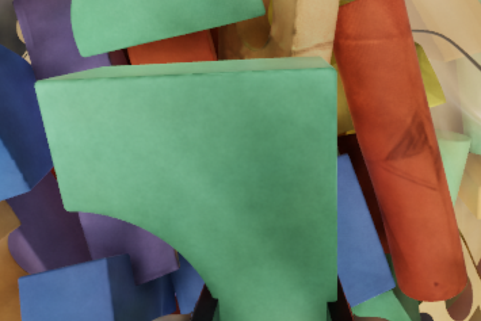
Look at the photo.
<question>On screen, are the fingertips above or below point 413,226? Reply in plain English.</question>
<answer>The fingertips appear below point 413,226 in the picture.</answer>
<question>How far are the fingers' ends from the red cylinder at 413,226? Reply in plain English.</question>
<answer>Straight-line range from the fingertips to the red cylinder at 413,226: 8.4 cm.</answer>
